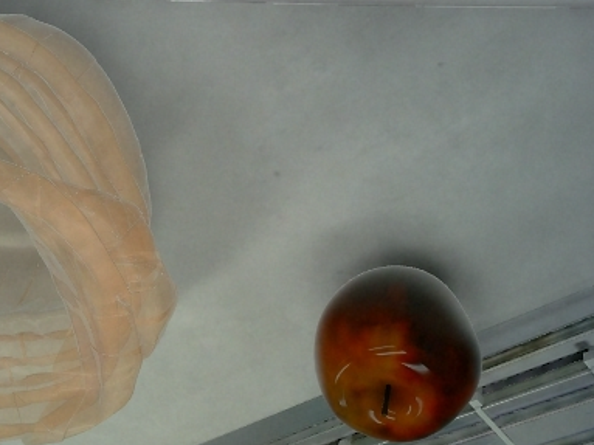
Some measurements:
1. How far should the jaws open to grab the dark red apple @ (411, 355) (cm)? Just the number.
7.4
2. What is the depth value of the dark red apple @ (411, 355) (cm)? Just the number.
31.2
